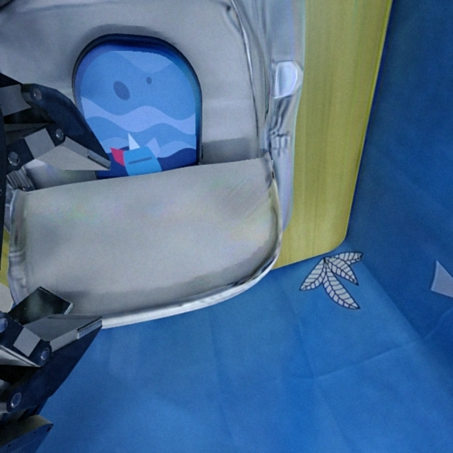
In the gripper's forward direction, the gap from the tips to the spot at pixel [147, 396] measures 32.9 cm.
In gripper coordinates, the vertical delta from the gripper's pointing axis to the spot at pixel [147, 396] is 27.5 cm down.
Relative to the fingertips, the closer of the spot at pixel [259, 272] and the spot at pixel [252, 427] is the spot at pixel [259, 272].
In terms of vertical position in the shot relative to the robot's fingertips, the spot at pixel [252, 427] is further down.
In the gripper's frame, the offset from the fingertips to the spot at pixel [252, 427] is 9.8 cm right, 28.9 cm down and 28.5 cm forward.
